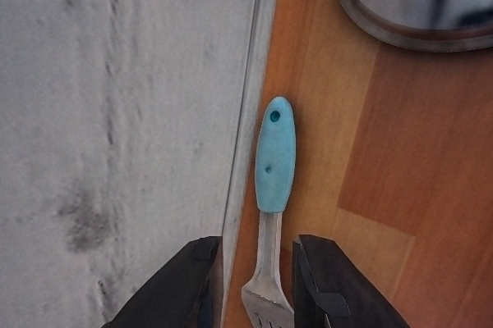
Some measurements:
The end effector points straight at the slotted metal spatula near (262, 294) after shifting 1 mm to the right and 26 mm down.
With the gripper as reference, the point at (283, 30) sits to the right.
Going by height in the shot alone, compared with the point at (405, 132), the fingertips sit lower.
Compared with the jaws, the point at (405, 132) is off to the right.
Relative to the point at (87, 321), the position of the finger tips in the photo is higher.
